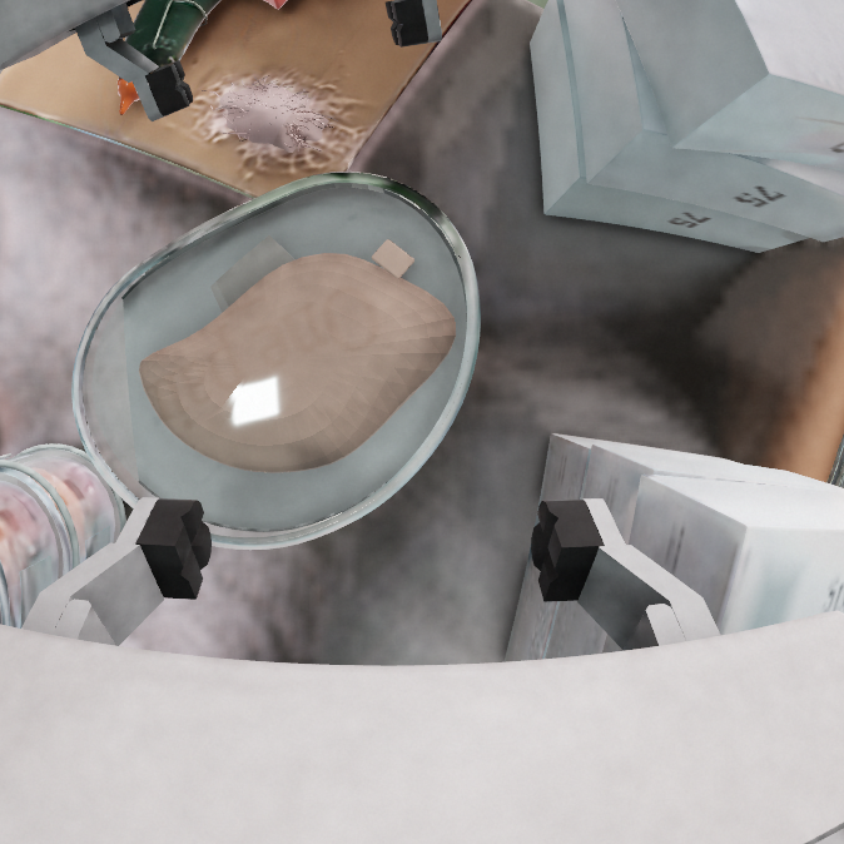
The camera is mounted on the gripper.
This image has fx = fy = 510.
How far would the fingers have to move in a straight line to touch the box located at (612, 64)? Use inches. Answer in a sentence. The distance separating the box located at (612, 64) from the fingertips is 8.6in.
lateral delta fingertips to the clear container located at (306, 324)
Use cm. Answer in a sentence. The left-right offset of the clear container located at (306, 324) with respect to the end effector is 2.4cm to the left.
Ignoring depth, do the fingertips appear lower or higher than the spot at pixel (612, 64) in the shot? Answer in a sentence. In the shot, the fingertips appear lower than the spot at pixel (612, 64).
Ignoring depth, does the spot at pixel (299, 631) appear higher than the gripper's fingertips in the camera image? No.
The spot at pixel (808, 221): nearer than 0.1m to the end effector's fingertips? no
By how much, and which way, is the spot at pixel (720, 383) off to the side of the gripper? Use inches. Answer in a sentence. Laterally, the spot at pixel (720, 383) lies away from the gripper tips by 9.2in to the right.
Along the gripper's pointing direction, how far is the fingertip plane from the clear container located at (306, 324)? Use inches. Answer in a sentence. Moving straight along its axis, the tool tip reaches the level of the clear container located at (306, 324) after 3.1in.
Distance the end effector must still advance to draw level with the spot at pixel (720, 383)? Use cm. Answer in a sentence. Moving straight along its axis, the tool tip reaches the level of the spot at pixel (720, 383) after 18.3cm.
